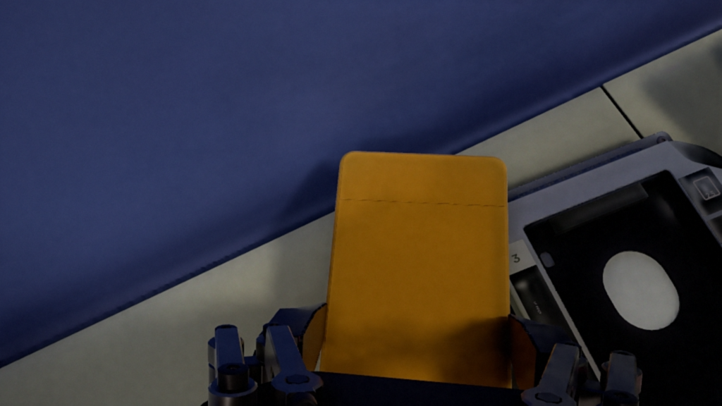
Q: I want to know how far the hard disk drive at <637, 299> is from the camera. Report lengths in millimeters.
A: 256 millimeters
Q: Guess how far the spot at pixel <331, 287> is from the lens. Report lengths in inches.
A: 8.9 inches
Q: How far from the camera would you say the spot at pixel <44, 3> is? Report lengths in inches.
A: 5.7 inches
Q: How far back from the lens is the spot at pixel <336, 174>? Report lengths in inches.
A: 11.6 inches
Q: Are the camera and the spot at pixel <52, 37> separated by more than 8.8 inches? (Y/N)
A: N
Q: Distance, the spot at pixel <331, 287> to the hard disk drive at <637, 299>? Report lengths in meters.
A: 0.135 meters
